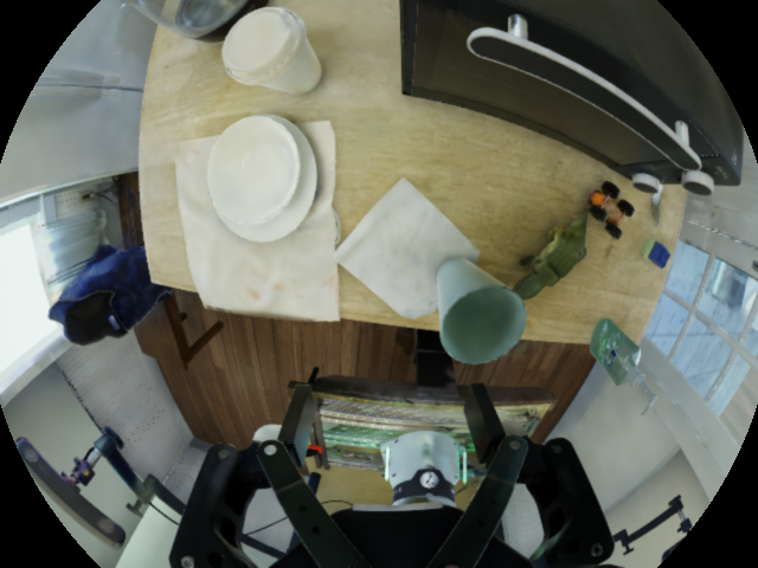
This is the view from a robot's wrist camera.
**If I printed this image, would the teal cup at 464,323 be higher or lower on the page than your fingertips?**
Higher.

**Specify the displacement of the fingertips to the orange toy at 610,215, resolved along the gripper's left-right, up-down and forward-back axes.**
Right by 306 mm, then up by 92 mm, then forward by 171 mm.

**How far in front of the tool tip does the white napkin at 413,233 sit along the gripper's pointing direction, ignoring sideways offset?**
231 mm.

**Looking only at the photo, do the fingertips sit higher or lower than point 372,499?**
Higher.

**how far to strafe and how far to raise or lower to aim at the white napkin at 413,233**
Right by 39 mm, then up by 40 mm.

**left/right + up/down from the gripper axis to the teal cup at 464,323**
Right by 97 mm, then down by 54 mm.

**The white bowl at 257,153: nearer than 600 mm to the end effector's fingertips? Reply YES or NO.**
YES.

